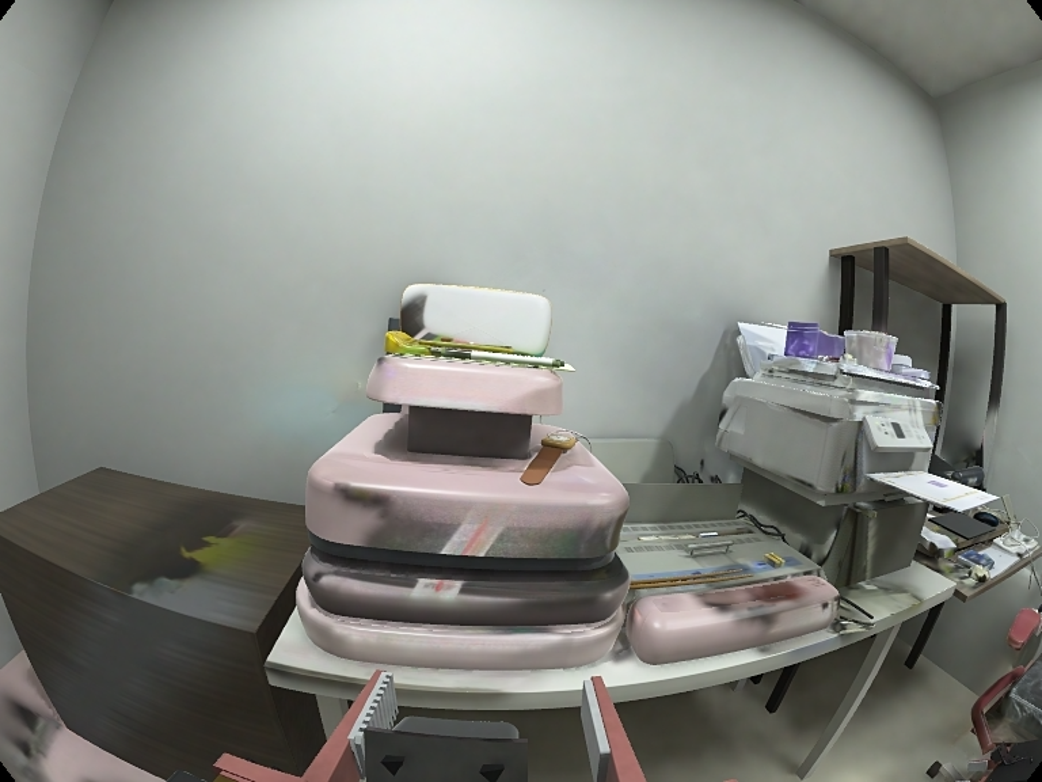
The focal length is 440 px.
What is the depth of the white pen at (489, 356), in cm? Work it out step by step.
True size ~ 14.2 cm
Endpoints: (441, 352), (564, 364)
Size in the image = sqrt((564 - 441)**2 + (364 - 352)**2) = 124 px
Depth = focal length * true size / size in the image = 440 * 14.2 / 124 = 50.4 cm
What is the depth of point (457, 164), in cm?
87.6
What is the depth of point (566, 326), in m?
0.952
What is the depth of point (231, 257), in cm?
83.4
